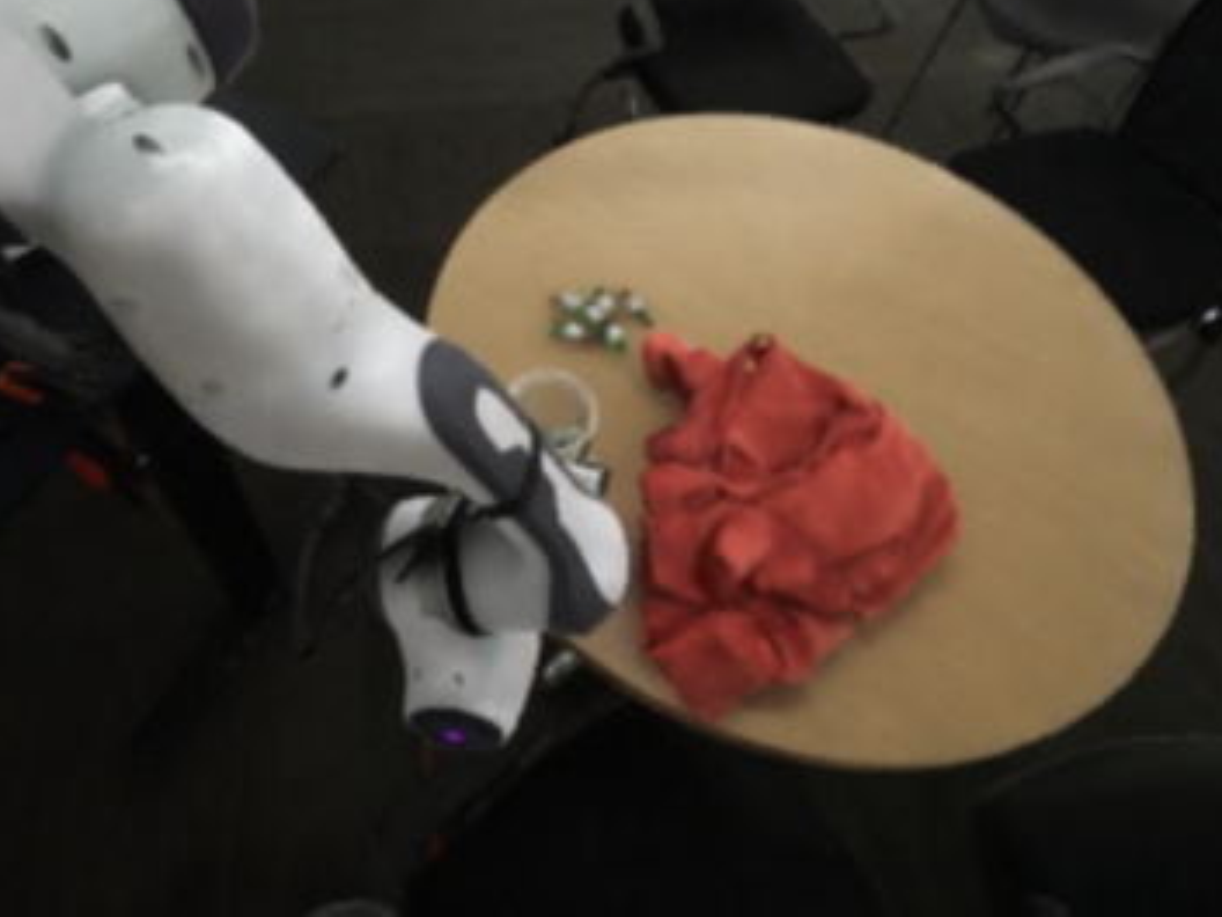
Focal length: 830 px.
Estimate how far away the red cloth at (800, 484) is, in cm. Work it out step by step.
Actual size ≈ 33.0 cm
Edge pixels: (794, 683), (804, 361)
Apparent size = √((804 − 794)² + (683 − 361)²) = 322 px
Distance from the camera = focal length × actual size / apparent size = 830 × 33.0 / 322 = 85.1 cm
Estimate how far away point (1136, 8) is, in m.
1.904
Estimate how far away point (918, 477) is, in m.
0.830
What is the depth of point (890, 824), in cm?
138.6
